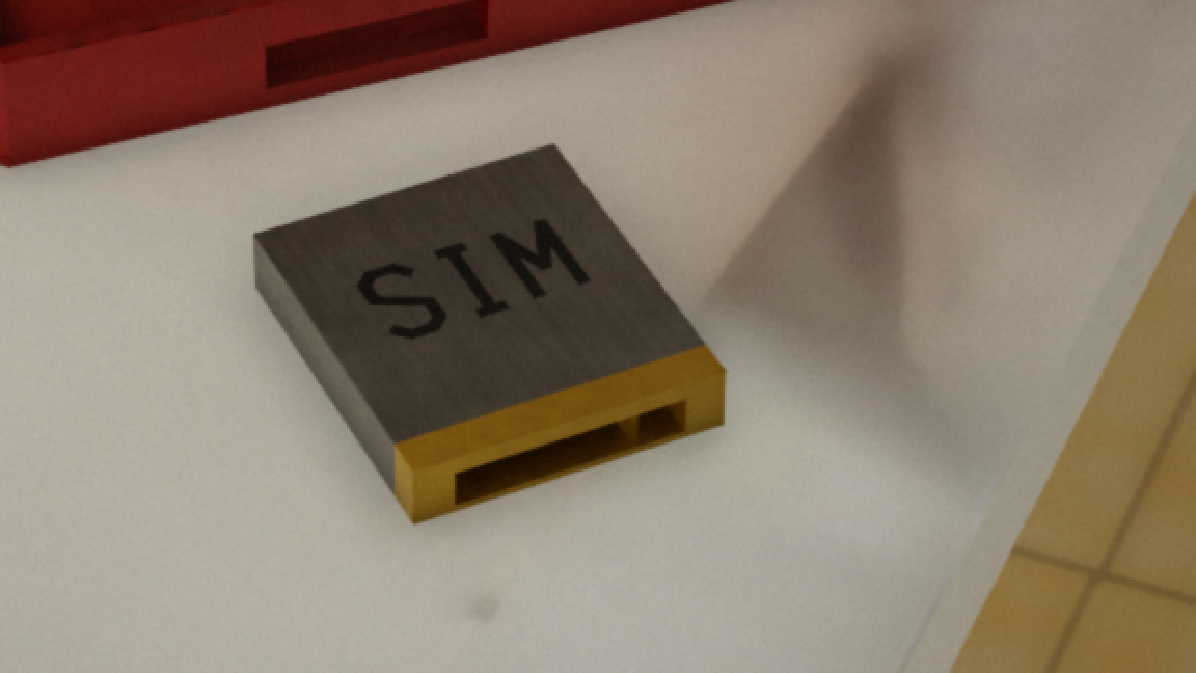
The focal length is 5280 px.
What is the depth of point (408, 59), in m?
0.630
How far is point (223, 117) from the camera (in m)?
0.626
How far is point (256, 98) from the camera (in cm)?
62.6
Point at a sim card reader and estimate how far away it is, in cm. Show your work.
Position in the image: (455, 391)
Edges: (320, 383), (653, 276)
Span in pixels = √((653 - 320)² + (383 - 276)²) = 350 px
True span ≈ 3.9 cm
Distance = focal length · true span / span in pixels = 5280 · 3.9 / 350 = 58.8 cm
